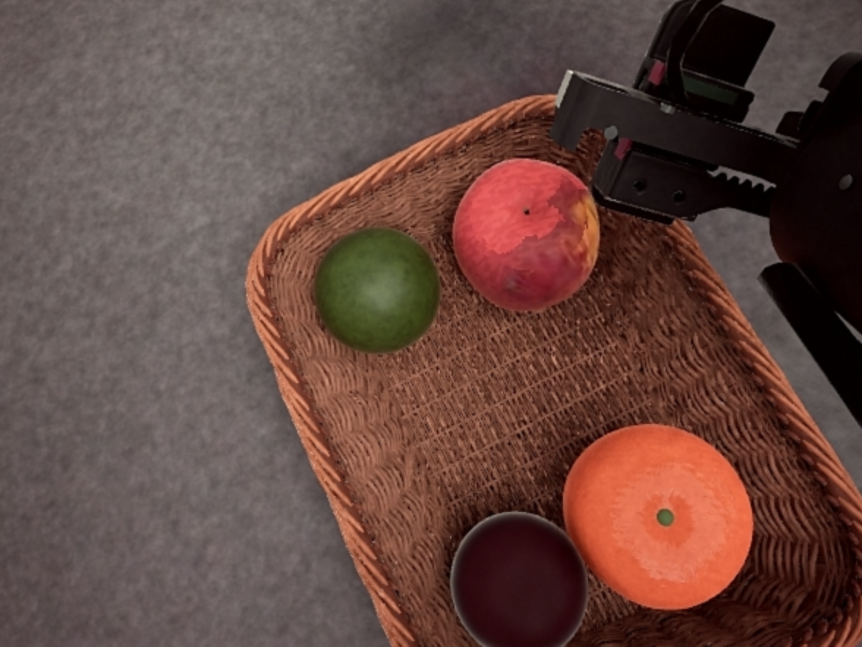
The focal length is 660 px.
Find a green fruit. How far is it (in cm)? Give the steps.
Location: (383, 275)
Edges: (377, 226), (377, 355)
Span in the image = 355 - 226 = 129 px
True span ≈ 6.5 cm
Depth = focal length · true span / span in the image = 660 · 6.5 / 129 = 33.3 cm
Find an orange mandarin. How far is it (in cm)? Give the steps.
Location: (661, 533)
Edges: (597, 576), (720, 453)
Span in the image = √((720 - 597)² + (576 - 453)²) = 174 px
True span ≈ 7.3 cm
Depth = focal length · true span / span in the image = 660 · 7.3 / 174 = 27.7 cm
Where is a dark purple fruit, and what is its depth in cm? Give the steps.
Location: (500, 559)
Edges: (450, 579), (587, 579)
Span in the image = 587 - 450 = 137 px
True span ≈ 5.8 cm
Depth = focal length · true span / span in the image = 660 · 5.8 / 137 = 27.9 cm
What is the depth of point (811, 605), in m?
0.276
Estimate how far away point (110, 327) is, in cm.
39.6
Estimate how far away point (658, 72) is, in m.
0.170
